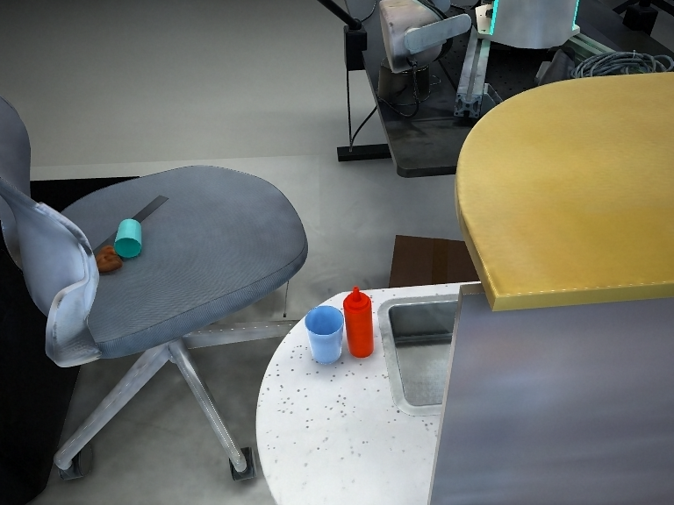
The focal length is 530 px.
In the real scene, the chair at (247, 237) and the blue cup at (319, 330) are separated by 39.3 centimeters, point to point.
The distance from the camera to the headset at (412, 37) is 78.8 centimeters.
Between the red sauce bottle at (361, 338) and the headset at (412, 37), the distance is 45.6 centimeters.
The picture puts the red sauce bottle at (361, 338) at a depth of 65.9 centimeters.
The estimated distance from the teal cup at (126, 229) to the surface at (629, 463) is 89.9 centimeters.
